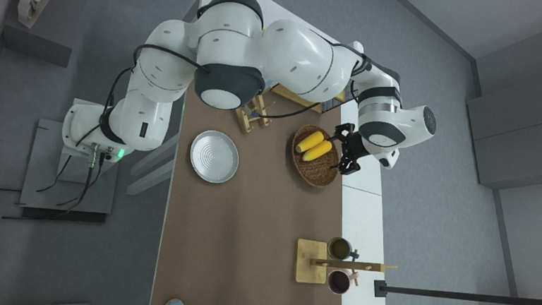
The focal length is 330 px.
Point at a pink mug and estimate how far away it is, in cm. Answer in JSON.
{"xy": [334, 284], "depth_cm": 122.1}
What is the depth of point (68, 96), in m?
1.621
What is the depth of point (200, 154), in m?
1.132
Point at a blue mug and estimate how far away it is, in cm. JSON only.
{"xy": [340, 246], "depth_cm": 124.5}
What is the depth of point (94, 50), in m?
1.748
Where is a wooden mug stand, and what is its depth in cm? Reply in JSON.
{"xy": [312, 267], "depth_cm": 131.4}
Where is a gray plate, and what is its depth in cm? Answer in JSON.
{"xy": [210, 166], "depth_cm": 114.5}
